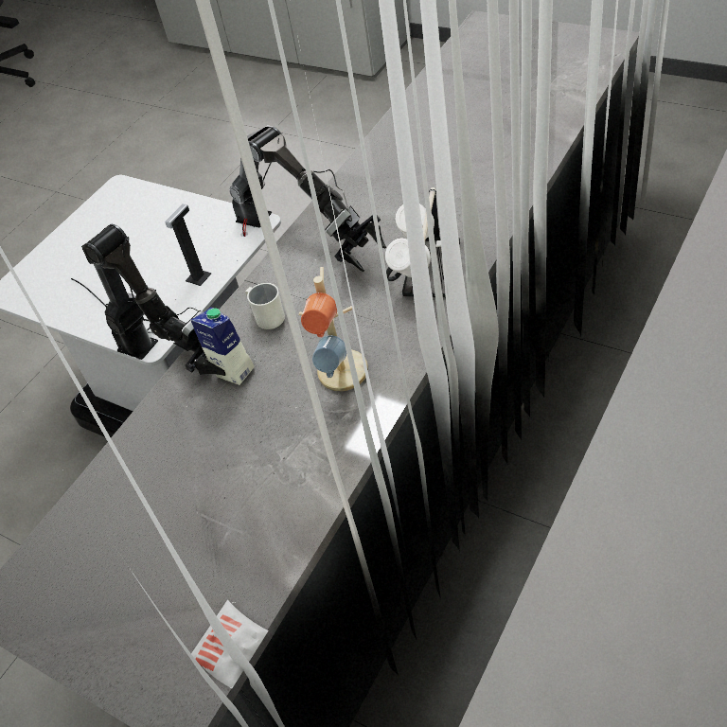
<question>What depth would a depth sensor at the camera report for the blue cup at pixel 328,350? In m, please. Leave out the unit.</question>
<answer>2.01</answer>
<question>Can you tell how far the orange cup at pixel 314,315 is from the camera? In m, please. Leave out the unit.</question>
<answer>1.91</answer>
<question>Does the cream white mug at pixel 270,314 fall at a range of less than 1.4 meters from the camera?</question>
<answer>No</answer>
